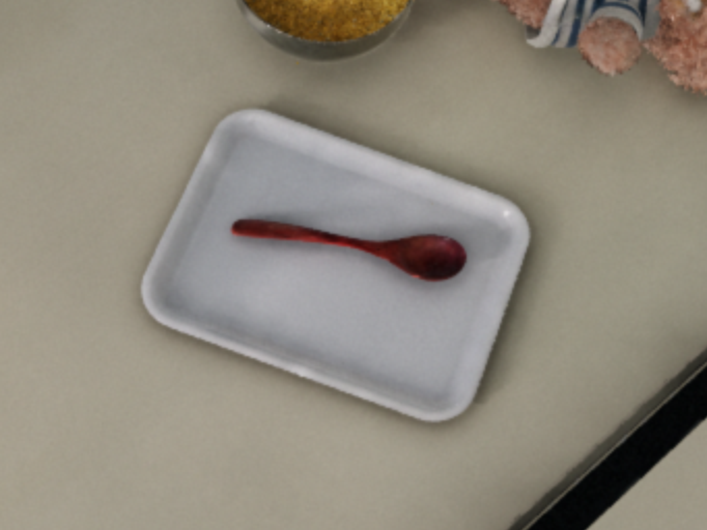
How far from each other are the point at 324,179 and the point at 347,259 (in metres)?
0.071

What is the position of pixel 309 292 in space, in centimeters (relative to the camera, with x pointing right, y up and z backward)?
(-3.2, -2.1, -115.6)

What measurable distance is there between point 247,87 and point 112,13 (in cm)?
12.9

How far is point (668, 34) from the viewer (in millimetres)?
1216

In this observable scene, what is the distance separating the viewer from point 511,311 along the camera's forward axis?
1.164 meters

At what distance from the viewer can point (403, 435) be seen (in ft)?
3.668

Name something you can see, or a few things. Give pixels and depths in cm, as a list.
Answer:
- white tray (355,342): 114.2 cm

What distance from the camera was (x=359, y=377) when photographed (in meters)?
1.129

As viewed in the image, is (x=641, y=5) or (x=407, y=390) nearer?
(x=407, y=390)

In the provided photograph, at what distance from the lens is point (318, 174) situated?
1197 mm

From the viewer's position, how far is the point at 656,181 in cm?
122.0

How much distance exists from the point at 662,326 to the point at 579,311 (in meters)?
0.066

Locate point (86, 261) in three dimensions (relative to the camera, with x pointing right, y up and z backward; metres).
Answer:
(-0.199, 0.003, -1.158)

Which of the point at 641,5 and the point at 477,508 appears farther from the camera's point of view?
the point at 641,5

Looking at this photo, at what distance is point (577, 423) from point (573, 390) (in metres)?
0.026

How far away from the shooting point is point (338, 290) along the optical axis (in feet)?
3.799

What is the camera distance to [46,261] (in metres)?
1.156
